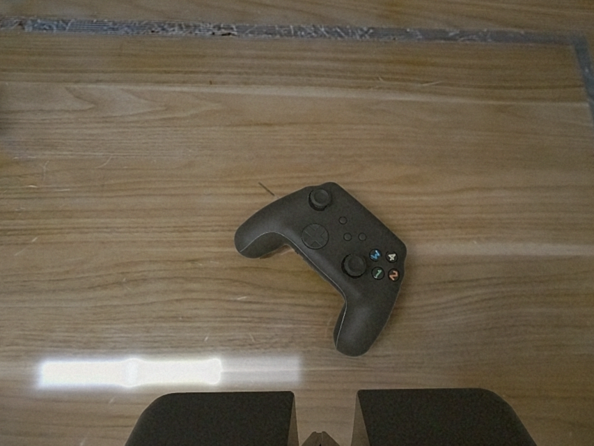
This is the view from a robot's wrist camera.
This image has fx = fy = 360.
Q1. Exercise: find the lateral displacement from the fingertips to the black game controller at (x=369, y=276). [centimeters] Return JSON. Positive means right.
A1. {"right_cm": 4.7}

Q2. From the wrist camera view, how far is the spot at (x=37, y=349) from the fingertips? [centimeters] Return JSON.
A2. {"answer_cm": 28.9}

Q3. Distance of the black game controller from the lens? [centimeters] Return JSON.
A3. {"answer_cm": 30.1}

Q4. Estimate the straight-line distance from the gripper tips to the spot at (x=190, y=207). [centimeters] Return JSON.
A4. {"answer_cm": 26.1}

Q5. In the approach direction, what's the distance between the fingertips and the spot at (x=241, y=173)? [centimeters] Return JSON.
A5. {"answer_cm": 25.5}

Q6. how about the spot at (x=241, y=173), up or down from the gripper's centerline in the gripper cam? Return JSON.
A6. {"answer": "up"}

Q7. Relative to my fingertips, how far to the side is the spot at (x=241, y=173)? [centimeters] Return JSON. Count right as positive.
A7. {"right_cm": -7.2}

